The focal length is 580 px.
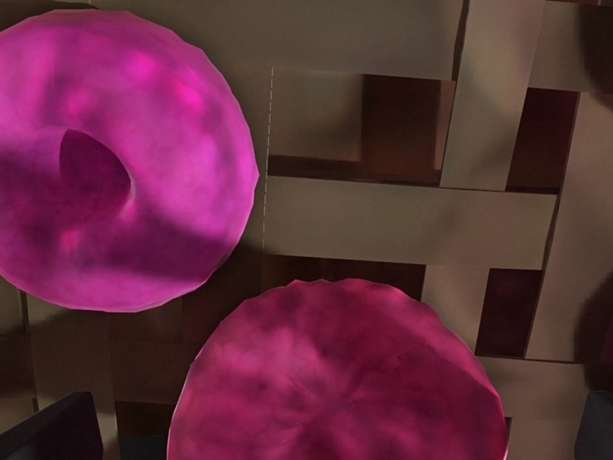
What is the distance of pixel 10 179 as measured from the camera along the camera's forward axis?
0.315ft

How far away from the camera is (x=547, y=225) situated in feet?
0.421

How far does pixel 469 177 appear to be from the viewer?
0.407 ft

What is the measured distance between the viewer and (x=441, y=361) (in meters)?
0.109

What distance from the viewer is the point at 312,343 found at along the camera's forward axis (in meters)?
0.112

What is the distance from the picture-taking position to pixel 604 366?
14.0cm

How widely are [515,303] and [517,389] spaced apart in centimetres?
41.9

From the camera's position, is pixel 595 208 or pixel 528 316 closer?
pixel 595 208

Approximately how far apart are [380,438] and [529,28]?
0.084 meters

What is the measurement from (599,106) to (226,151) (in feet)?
0.260

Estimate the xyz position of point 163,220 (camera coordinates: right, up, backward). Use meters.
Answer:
(-0.024, 0.002, -0.097)

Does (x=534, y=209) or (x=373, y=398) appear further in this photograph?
(x=534, y=209)

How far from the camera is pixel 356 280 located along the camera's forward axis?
12.2 centimetres

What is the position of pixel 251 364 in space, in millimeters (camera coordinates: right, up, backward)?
(-10, -26, -110)

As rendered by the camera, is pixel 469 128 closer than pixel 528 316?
Yes

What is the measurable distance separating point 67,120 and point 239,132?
0.029 metres

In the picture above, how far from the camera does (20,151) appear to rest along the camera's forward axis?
0.096 m

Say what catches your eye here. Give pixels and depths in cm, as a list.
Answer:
- pink ring [100, 224]: 9.9 cm
